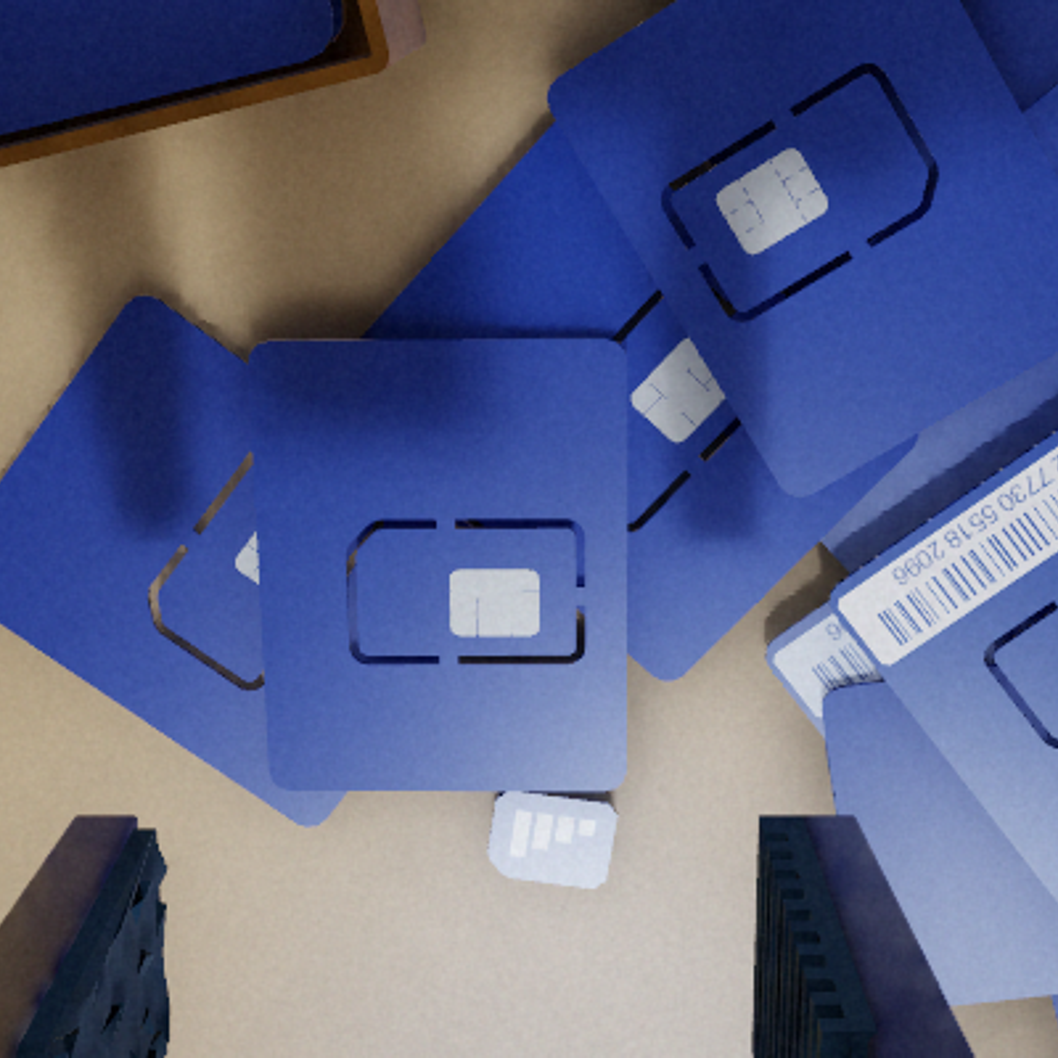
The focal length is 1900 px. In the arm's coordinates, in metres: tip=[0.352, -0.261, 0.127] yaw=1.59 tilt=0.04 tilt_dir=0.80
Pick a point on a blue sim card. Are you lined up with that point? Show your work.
Blue sim card: at (509, 720)
Going straight down, the gripper lands at: (470, 725)
Gap right in the image ≈ 0.005 m
Gap up in the image ≈ 0.001 m
Image right, in the arm's axes = (cos(yaw), sin(yaw)) = (cos(1.59), sin(1.59)) = (-0.019, 1.000)
Image up, in the arm's axes = (-sin(yaw), cos(yaw)) = (-1.000, -0.019)
Move = gap right × image right + gap up × image up = 0.005 × (-0.019, 1.000) + 0.001 × (-1.000, -0.019) = (-0.001, 0.005) m
Target = tip + move = (0.352, -0.261) + (-0.001, 0.005) = (0.351, -0.256) m
Length of the move = √((-0.001)² + 0.005²) = 0.005 m
Lined up (within 0.02 m)? 0.005 < 0.02, so yes
